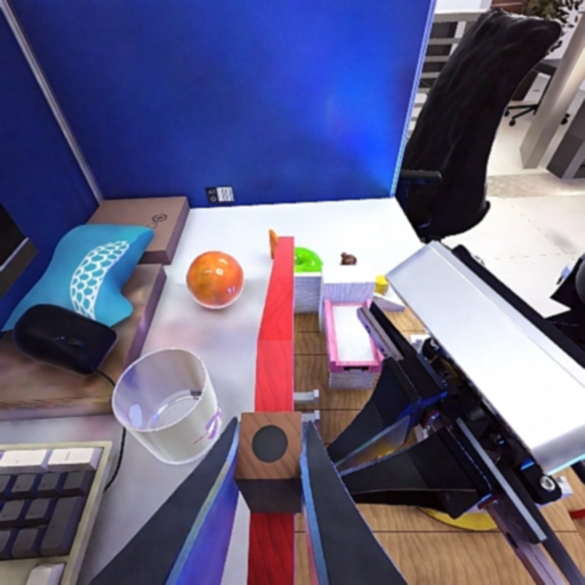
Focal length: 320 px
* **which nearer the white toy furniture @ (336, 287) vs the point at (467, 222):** the white toy furniture @ (336, 287)
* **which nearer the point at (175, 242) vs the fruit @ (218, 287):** the fruit @ (218, 287)
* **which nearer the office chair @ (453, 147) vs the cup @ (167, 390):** the cup
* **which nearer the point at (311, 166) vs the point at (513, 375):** the point at (513, 375)
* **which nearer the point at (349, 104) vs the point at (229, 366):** the point at (229, 366)
